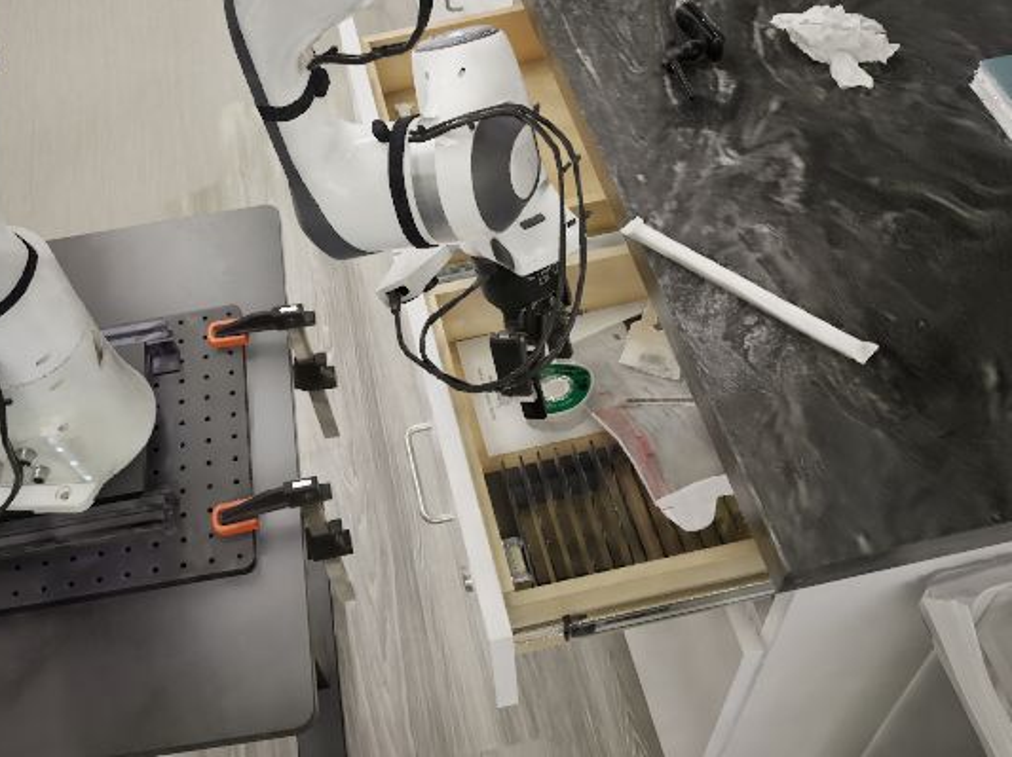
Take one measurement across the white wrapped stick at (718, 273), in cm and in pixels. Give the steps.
Physical size ~ 23.7 cm
Endpoints: (626, 224), (871, 356)
Apparent size = sqrt((871 - 626)**2 + (356 - 224)**2) = 278 px
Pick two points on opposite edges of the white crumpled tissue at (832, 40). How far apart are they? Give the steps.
Physical size ~ 6.0 cm
Endpoints: (815, 60), (857, 15)
Apparent size = sqrt((857 - 815)**2 + (60 - 15)**2) = 62 px
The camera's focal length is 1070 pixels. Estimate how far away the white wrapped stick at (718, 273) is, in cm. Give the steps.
Depth = focal length * physical size / apparent size = 1070 * 23.7 / 278 = 91.2 cm
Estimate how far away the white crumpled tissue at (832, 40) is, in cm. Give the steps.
Depth = focal length * physical size / apparent size = 1070 * 6.0 / 62 = 103.5 cm
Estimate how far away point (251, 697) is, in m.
0.875
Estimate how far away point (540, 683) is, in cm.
161.2
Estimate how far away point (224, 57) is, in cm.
259.3
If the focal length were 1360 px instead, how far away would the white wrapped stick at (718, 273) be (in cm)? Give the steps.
Depth = focal length * physical size / apparent size = 1360 * 23.7 / 278 = 115.9 cm
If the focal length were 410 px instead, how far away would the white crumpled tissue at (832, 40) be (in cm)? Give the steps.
Depth = focal length * physical size / apparent size = 410 * 6.0 / 62 = 39.7 cm
